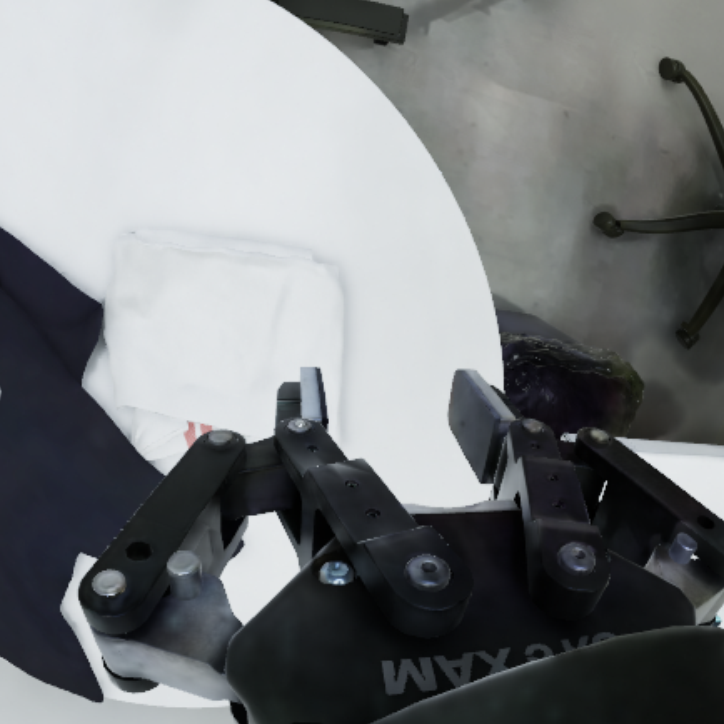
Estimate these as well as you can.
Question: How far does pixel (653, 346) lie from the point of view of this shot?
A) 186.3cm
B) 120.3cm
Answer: B) 120.3cm

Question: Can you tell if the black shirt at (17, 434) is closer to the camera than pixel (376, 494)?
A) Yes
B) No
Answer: B) No

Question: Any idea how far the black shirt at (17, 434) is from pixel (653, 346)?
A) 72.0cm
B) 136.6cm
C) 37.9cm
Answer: B) 136.6cm

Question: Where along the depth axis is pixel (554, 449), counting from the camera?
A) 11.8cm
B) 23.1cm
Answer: A) 11.8cm

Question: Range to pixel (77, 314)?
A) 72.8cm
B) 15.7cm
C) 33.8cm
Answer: C) 33.8cm

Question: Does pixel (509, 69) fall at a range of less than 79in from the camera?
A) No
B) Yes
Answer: B) Yes

